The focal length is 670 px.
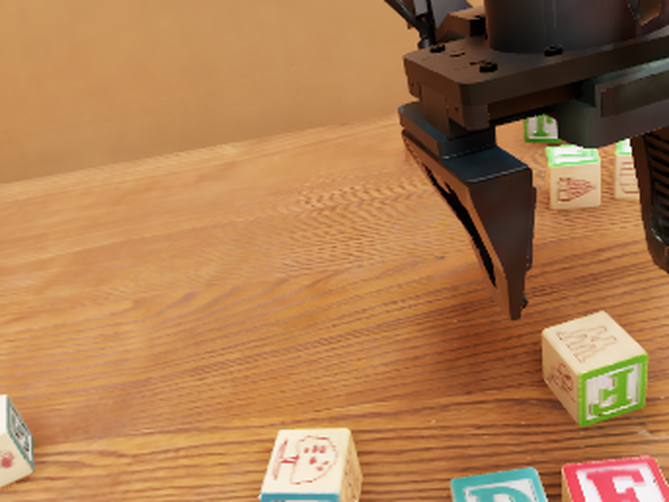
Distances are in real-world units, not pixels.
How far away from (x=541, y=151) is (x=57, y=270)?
14.40 inches

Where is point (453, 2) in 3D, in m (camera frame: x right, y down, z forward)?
(0.050, -0.105, 0.284)

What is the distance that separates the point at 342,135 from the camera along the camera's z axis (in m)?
0.60

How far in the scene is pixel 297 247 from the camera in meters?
0.45

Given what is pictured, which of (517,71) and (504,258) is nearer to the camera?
(517,71)

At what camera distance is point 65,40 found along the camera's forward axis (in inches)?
24.84

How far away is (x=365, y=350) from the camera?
34.1 cm

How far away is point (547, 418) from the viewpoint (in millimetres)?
279

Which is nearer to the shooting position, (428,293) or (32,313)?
(428,293)

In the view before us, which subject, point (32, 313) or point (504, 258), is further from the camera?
point (32, 313)

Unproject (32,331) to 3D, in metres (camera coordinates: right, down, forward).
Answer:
(-0.192, 0.051, 0.422)

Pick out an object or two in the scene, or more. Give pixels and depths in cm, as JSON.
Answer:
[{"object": "cube", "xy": [591, 352], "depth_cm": 26.4}]

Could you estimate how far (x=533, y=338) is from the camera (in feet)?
1.06

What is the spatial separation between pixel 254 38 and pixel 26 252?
10.67 inches

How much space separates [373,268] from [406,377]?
0.332 feet

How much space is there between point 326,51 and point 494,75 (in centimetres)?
44.3

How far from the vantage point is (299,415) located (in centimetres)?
31.0

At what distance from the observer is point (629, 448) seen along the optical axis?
0.26m
